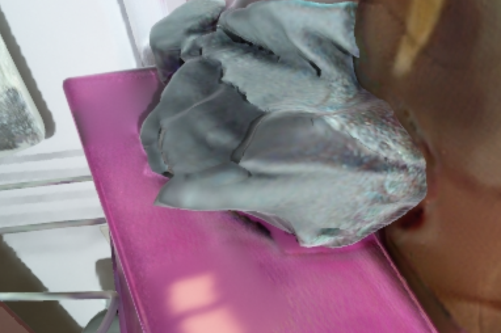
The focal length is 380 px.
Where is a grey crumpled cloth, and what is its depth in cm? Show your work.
Pixel: (278, 88)
Edge pixels: (144, 120), (401, 124)
Size in pixels = √((401 − 144)² + (124 − 120)²) = 257 px
Real size ≈ 11.5 cm
Depth = focal length × real size / size in pixels = 380 × 11.5 / 257 = 17.0 cm
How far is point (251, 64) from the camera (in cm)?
18.4
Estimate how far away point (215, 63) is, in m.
0.188
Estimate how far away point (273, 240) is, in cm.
19.3
